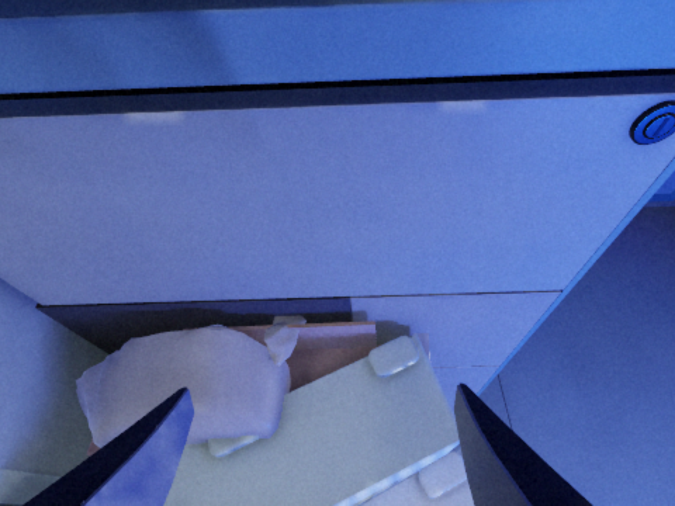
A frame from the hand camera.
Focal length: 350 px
[request] Please tell me the depth of point (288, 353) as seen from the camera. Report lengths in centimeters. Answer in a sentence.
[reply] The camera is 26.5 centimetres from point (288, 353).
[request] How far off is point (453, 222) from whoever took this picture? Report lengths in centimeters. Answer in a sentence.
[reply] It's about 19.0 centimetres away.
[request] Estimate the camera's range to point (186, 75). Report lengths in centimeters. Tell me briefly.
[reply] About 13.2 centimetres from the camera.
[request] Measure point (238, 481) to point (467, 68), straight line. Report lengths in centimeters. Answer in a sentence.
[reply] They're about 26.7 centimetres apart.
[request] How far is point (58, 197) from me, looking through this camera? Report lengths in centimeters. Tell me briefly.
[reply] Approximately 18.3 centimetres.
